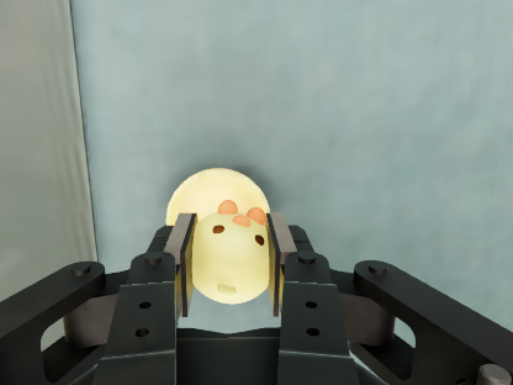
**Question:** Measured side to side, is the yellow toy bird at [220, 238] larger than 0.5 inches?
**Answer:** yes

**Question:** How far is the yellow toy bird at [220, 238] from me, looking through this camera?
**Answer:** Roughly 5.4 inches.

